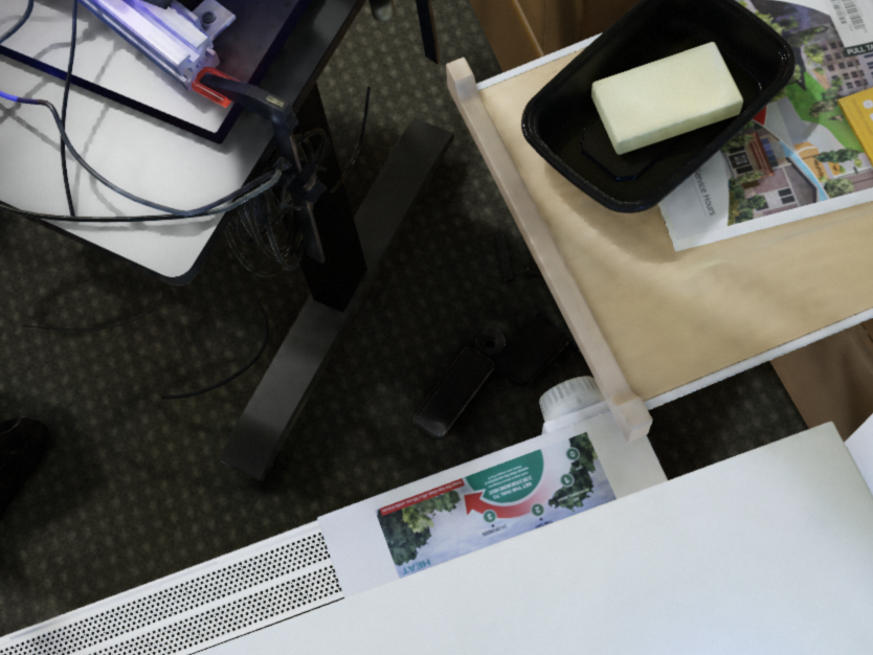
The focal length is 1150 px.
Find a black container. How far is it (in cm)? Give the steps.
Pixel: (559, 106)
Edge pixels: (565, 178), (749, 9)
Size in pixels = sqrt((749 - 565)^2 + (178 - 9)^2) = 250 px
Physical size: about 22.6 cm
Distance = focal length * physical size / size in pixels = 1150 * 22.6 / 250 = 104.0 cm
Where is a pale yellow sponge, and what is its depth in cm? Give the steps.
Pixel: (674, 92)
Edge pixels: (602, 120), (731, 76)
Size in pixels = sqrt((731 - 602)^2 + (120 - 76)^2) = 136 px
Physical size: about 11.6 cm
Distance = focal length * physical size / size in pixels = 1150 * 11.6 / 136 = 98.1 cm
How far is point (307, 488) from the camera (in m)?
1.69
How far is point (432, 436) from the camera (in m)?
1.68
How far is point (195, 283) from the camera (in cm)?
183.0
